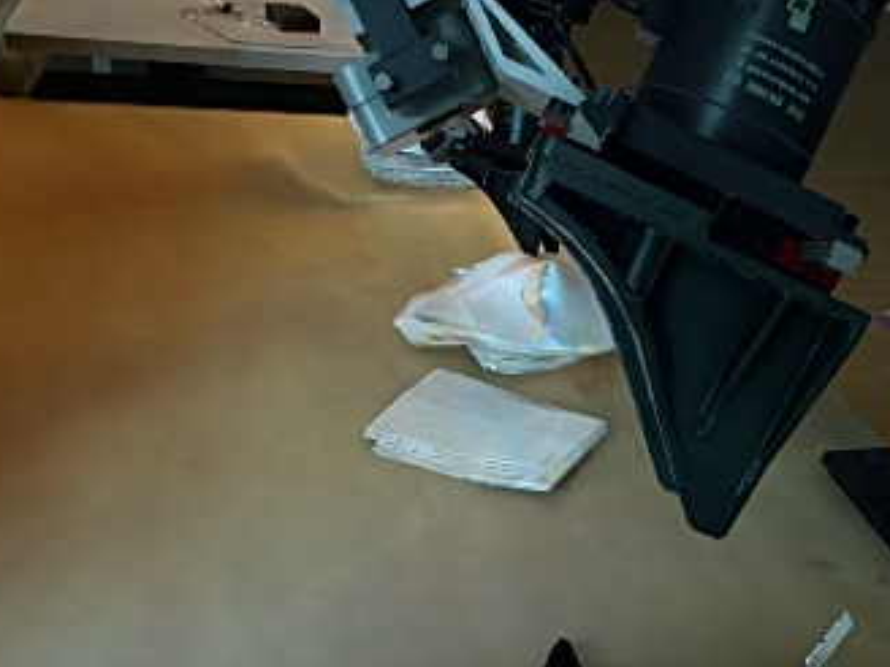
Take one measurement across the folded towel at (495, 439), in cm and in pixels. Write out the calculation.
True size ≈ 15.9 cm
Opposite edges: (391, 405), (572, 464)
Size in pixels = √((572 - 391)² + (464 - 405)²) = 190 px
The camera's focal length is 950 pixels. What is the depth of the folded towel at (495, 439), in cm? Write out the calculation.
Distance = focal length · true size / size in pixels = 950 · 15.9 / 190 = 79.5 cm
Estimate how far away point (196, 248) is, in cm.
100.4
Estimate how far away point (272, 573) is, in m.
0.626
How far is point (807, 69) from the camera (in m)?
0.256
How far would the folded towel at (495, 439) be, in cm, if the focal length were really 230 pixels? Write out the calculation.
Distance = focal length · true size / size in pixels = 230 · 15.9 / 190 = 19.2 cm
